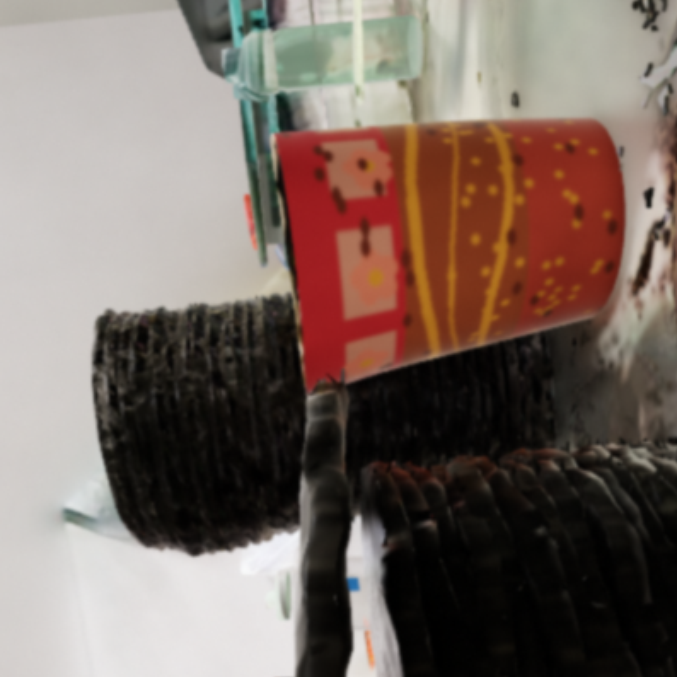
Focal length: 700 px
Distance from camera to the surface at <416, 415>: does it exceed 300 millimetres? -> Yes.
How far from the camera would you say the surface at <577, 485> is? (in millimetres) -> About 290 millimetres.
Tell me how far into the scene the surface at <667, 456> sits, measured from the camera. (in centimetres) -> About 32.3 centimetres.
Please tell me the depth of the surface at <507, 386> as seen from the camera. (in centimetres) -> About 54.4 centimetres.
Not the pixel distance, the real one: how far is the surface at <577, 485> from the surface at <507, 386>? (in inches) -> About 10.1 inches.
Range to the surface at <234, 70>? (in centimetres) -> About 90.9 centimetres.
